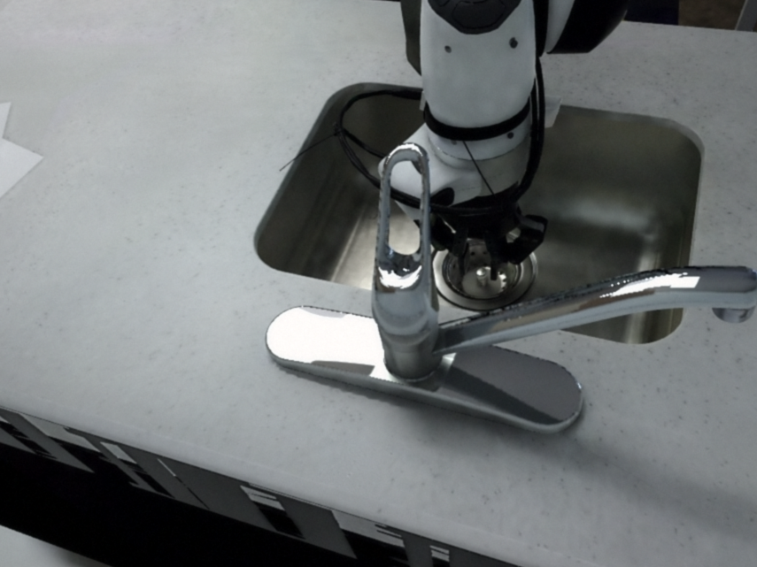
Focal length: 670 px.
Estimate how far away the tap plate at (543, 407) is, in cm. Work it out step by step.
True size: about 25.4 cm
Opposite edges: (269, 325), (581, 406)
Size in the image = sqrt((581 - 269)^2 + (406 - 325)^2) = 322 px
Depth = focal length * true size / size in the image = 670 * 25.4 / 322 = 52.9 cm
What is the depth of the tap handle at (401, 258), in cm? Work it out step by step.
True size: about 13.0 cm
Opposite edges: (394, 147), (407, 334)
Size in the image = sqrt((407 - 394)^2 + (334 - 147)^2) = 187 px
Depth = focal length * true size / size in the image = 670 * 13.0 / 187 = 46.6 cm
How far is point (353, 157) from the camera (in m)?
0.584
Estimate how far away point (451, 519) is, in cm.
46.0
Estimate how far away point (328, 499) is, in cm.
37.3
